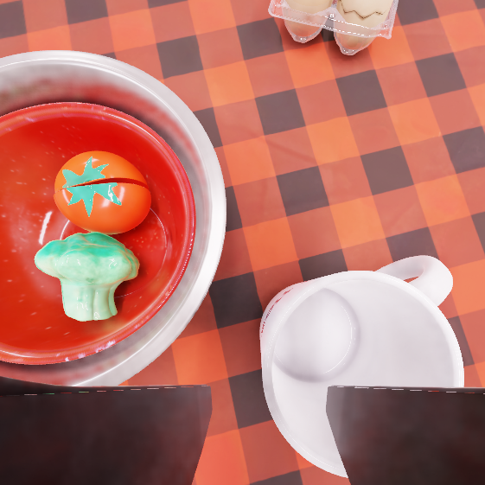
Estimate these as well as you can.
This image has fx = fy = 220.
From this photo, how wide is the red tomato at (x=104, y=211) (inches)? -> 1.4
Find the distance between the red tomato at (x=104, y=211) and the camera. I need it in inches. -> 5.8
